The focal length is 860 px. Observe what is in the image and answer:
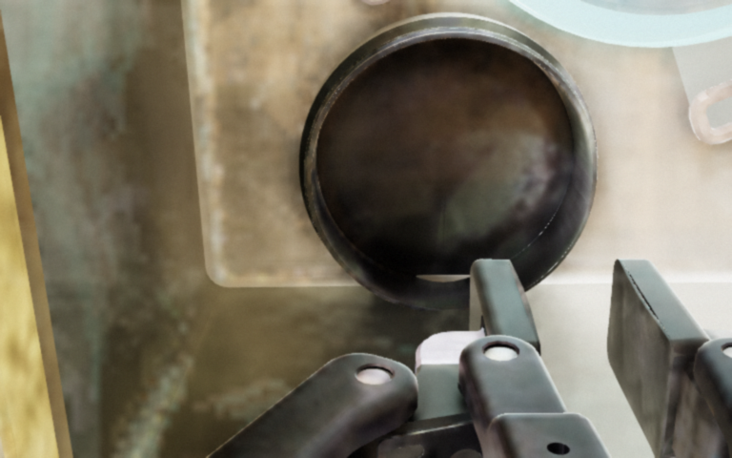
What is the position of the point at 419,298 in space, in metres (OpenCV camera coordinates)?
(0.018, 0.023, 0.286)

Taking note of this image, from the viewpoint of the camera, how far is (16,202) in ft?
0.504

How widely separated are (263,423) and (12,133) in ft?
0.249

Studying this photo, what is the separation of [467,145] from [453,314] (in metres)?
0.056

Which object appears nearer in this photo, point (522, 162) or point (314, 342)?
point (314, 342)

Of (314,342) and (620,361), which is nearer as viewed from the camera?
(620,361)

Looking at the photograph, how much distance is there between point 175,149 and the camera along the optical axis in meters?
0.259

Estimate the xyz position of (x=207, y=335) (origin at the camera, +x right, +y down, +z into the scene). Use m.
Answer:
(-0.049, 0.033, 0.266)

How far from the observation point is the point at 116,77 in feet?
0.666

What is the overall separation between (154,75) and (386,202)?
0.093m

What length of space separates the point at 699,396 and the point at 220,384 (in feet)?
0.474

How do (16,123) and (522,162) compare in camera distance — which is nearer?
(16,123)

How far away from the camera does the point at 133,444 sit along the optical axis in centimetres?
20.7

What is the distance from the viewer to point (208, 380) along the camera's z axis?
0.240 meters

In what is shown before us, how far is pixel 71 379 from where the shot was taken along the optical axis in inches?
6.74

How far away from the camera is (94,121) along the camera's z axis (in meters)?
0.187

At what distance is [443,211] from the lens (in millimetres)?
295

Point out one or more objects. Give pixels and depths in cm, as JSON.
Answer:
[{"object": "round black container", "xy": [436, 95], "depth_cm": 28.2}]
